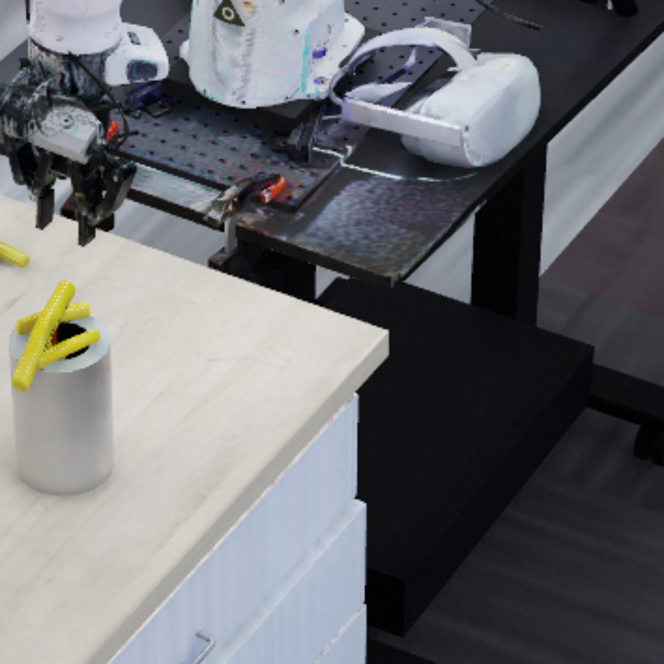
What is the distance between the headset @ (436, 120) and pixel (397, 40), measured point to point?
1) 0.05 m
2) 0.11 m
2

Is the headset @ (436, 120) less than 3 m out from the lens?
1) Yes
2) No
2

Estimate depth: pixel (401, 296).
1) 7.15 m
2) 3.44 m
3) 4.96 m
3

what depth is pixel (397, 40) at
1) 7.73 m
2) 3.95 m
2

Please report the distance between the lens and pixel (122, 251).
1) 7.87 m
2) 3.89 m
2

